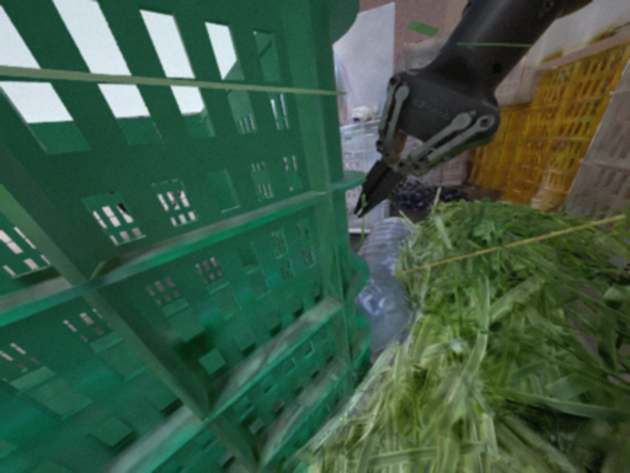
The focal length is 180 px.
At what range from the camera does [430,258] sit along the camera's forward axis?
0.28 metres

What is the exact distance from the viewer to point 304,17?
0.07 meters

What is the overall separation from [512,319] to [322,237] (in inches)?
7.39

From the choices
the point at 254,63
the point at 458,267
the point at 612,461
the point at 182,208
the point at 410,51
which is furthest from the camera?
the point at 410,51

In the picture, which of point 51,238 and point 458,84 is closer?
point 51,238

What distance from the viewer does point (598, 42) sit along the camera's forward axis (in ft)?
1.20

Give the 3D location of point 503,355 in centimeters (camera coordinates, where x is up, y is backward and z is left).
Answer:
(-10.4, -16.1, -16.5)

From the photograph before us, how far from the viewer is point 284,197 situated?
0.10 meters

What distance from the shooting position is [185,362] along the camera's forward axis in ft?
0.29

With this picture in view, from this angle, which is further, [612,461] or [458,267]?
[458,267]

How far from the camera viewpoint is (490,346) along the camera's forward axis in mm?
174

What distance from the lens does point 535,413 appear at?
0.14m

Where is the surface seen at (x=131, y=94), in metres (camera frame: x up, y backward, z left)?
(0.182, -0.236, 0.235)

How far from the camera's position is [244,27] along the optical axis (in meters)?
0.07

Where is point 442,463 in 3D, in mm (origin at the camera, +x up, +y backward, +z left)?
(-161, -131, -90)

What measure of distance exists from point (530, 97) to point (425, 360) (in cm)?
95.5

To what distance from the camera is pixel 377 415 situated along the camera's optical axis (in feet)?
0.57

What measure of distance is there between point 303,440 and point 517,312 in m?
0.24

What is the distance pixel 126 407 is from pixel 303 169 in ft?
0.44

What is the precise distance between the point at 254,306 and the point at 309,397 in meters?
0.11

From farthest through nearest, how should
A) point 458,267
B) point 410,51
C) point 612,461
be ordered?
1. point 410,51
2. point 458,267
3. point 612,461

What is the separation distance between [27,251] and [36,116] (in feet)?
0.65
